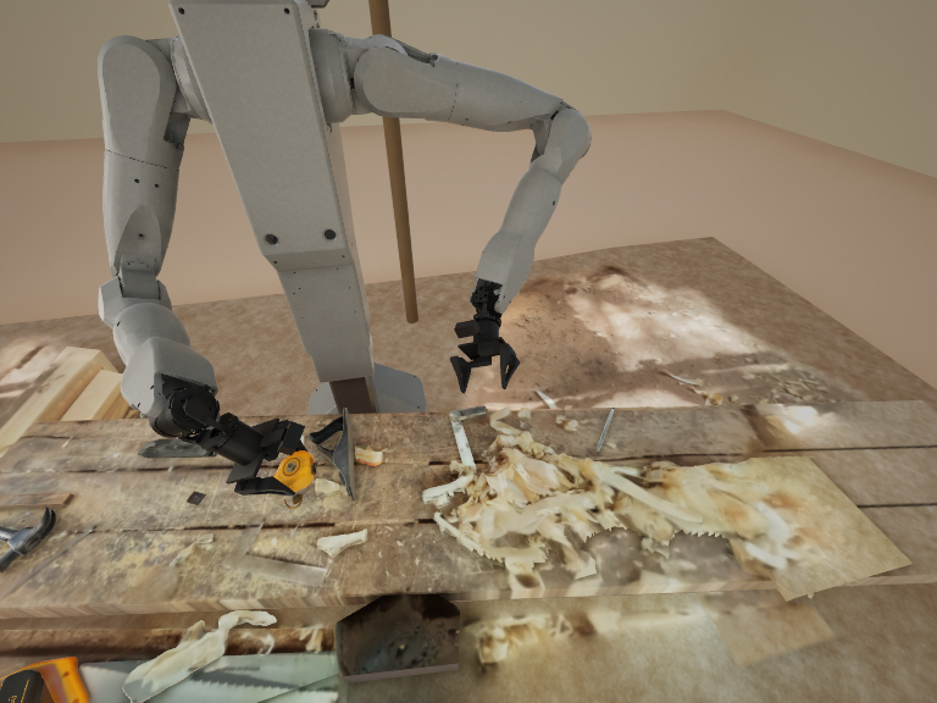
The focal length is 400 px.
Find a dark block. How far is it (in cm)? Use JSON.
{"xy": [431, 647], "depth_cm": 64.2}
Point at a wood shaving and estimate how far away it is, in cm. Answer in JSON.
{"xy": [198, 647], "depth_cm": 64.9}
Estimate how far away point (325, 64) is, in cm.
72.8
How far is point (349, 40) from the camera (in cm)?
76.2
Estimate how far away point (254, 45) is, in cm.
64.2
